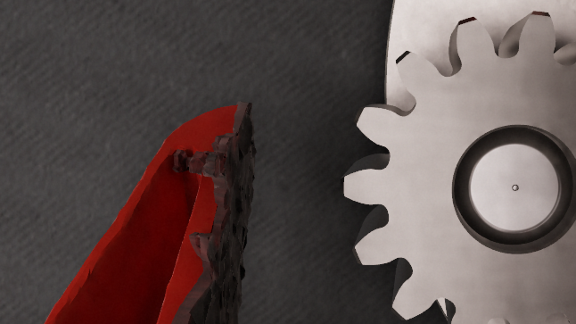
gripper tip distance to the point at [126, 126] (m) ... 0.064
